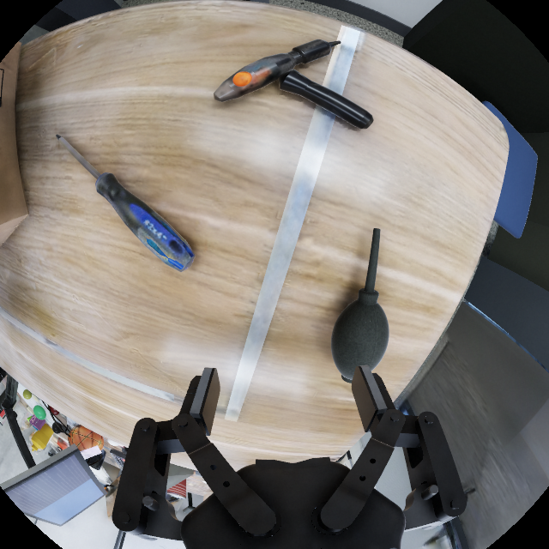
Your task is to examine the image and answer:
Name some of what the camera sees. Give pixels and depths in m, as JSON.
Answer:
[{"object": "blue handled screwdriver", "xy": [165, 233], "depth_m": 0.174}, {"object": "black air blower", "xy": [357, 334], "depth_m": 0.180}]

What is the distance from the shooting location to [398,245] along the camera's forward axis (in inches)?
7.92

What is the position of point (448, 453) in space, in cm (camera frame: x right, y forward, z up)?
(7.7, 6.5, -8.0)

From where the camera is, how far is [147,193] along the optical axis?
18.3 cm

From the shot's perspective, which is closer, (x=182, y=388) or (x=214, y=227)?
(x=214, y=227)

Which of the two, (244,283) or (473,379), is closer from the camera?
(244,283)

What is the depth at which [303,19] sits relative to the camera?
12.4 cm

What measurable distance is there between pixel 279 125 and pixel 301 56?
6.4 centimetres

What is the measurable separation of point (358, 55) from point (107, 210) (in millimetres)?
273

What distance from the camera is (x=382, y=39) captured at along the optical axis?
5.03 inches

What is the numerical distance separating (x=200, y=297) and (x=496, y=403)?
1467 millimetres

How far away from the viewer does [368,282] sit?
0.614 ft

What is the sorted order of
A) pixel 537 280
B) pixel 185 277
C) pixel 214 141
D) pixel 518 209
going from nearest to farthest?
pixel 214 141
pixel 185 277
pixel 518 209
pixel 537 280

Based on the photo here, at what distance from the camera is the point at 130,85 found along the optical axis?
143 mm

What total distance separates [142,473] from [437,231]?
28.0 centimetres

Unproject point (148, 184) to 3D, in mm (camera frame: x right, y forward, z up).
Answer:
(-111, 180, 80)

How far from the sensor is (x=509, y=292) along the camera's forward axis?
2.788 feet

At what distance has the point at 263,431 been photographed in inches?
11.86
